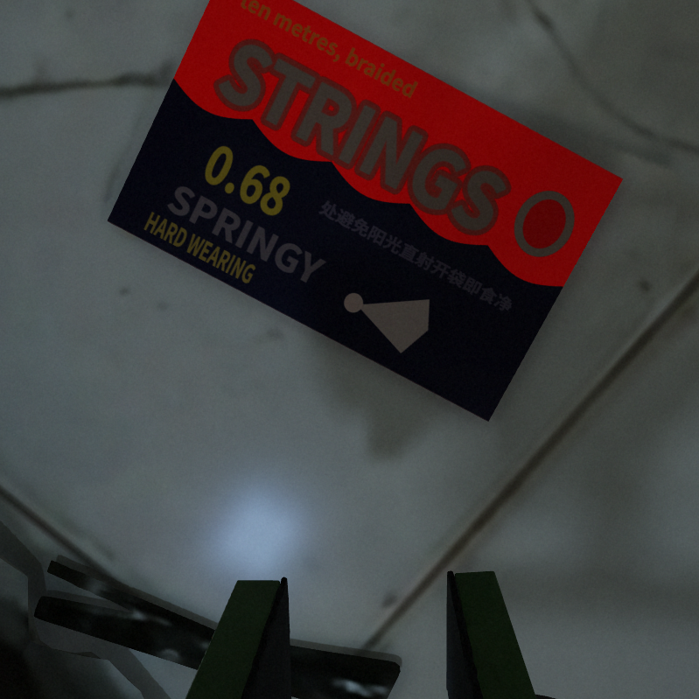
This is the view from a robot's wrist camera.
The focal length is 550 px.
- nearest pick (point (413, 217), point (274, 690)): point (274, 690)
- range point (133, 168) to point (274, 690): 14.6cm
- the black strip seen at (141, 632) observed depth: 17.2cm
- point (462, 144) camera depth: 16.2cm
- lens-to-point (133, 168) distance: 16.7cm
- camera depth of point (162, 611): 17.2cm
